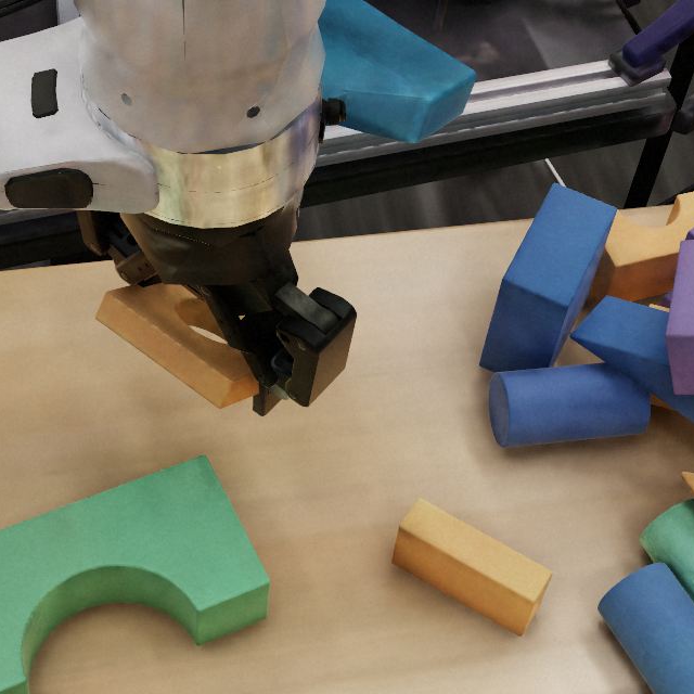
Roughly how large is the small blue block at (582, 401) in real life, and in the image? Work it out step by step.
Real size ~ 8.3 cm
Opposite edges: (489, 411), (650, 395)
Size in the image = sqrt((650 - 489)**2 + (411 - 395)**2) = 162 px
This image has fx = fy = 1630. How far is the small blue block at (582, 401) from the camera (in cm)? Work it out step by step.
Depth = focal length * real size / size in the image = 1630 * 8.3 / 162 = 83.5 cm
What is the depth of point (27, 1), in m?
0.988
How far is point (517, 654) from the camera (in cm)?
77.7
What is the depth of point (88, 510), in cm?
75.2
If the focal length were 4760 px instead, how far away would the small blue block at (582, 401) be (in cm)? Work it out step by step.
Depth = focal length * real size / size in the image = 4760 * 8.3 / 162 = 243.9 cm
